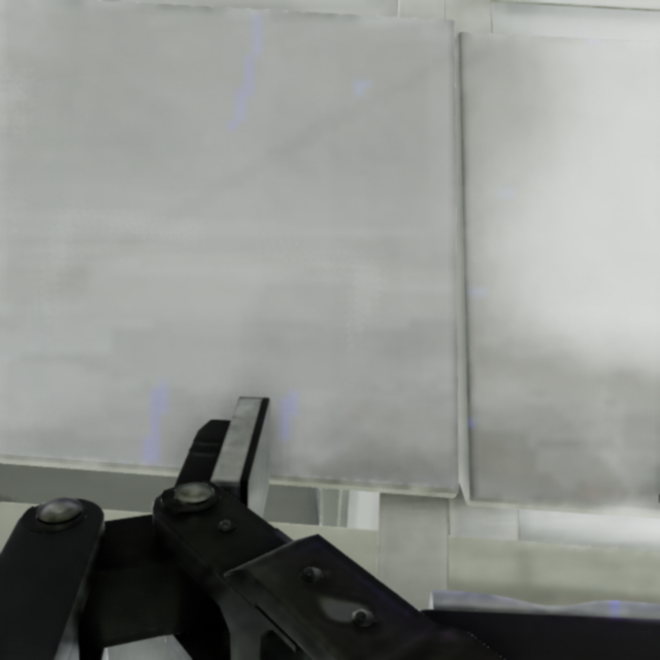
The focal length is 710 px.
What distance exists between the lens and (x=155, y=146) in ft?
0.69

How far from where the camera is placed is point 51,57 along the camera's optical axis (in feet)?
0.75

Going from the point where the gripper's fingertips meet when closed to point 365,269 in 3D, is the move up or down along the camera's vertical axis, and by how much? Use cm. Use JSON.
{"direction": "up", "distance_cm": 3.8}

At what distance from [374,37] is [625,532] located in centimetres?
16.8

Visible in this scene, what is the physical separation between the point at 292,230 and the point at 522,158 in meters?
0.07

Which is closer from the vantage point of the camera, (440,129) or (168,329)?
(168,329)

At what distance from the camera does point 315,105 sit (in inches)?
8.64

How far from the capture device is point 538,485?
166mm

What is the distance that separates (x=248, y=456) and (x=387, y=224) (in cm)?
9.5

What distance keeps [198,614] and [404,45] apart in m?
0.19

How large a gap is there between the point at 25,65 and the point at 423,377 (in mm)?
162

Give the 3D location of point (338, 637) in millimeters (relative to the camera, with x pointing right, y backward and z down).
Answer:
(1, -76, 33)

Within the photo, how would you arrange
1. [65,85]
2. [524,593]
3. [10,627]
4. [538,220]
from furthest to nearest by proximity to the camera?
[65,85] → [538,220] → [524,593] → [10,627]

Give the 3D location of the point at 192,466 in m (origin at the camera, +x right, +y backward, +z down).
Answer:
(-0.024, -0.127, 0.024)

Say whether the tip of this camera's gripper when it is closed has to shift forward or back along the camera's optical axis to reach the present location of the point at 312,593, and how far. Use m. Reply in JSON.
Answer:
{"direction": "back", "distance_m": 0.084}

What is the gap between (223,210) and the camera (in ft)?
0.66

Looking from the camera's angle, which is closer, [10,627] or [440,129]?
[10,627]

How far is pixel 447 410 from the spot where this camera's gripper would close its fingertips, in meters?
0.007

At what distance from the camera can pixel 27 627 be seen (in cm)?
8.0

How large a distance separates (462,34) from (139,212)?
0.409ft

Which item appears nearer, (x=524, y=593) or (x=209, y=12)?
(x=524, y=593)

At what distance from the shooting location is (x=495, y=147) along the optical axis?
0.21 metres

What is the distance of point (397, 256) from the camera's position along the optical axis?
0.19 meters

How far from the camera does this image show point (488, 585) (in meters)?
0.17

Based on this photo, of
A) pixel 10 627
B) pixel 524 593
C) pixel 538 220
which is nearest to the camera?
pixel 10 627

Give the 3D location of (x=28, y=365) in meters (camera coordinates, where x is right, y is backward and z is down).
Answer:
(-0.075, -0.178, 0.009)

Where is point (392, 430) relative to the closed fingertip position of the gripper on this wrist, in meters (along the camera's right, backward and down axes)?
(-0.015, -0.004, 0.003)
